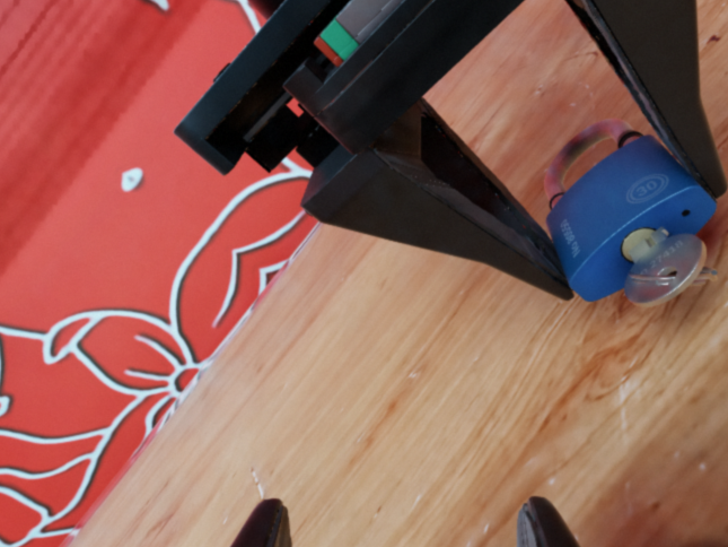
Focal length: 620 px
Operator: Compute the depth of point (360, 350) in camera coordinates. No need to be exact. Use a full sentence.
Robot: The range from the camera to point (360, 350) is 31 centimetres.
Operator: Which of point (610, 405) and point (46, 471) is at the front, depth-wise? Use a full sentence.
Robot: In the depth comparison of point (610, 405) and point (46, 471), the closer one is point (610, 405).
Operator: What's the range from the camera to the key @ (650, 278)? No need to be exact. Use a full sentence.
Robot: By my estimate, the key @ (650, 278) is 13 centimetres from the camera.
Operator: distance between the blue padlock @ (659, 185) and point (46, 471)? No need to be exact. Use a full sentence.
Robot: Measured in 3D, the distance from the blue padlock @ (659, 185) to point (46, 471) is 55 centimetres.
Operator: Am I right that the blue padlock @ (659, 185) is closer to the camera than point (53, 474), or not? Return a boolean.
Robot: true
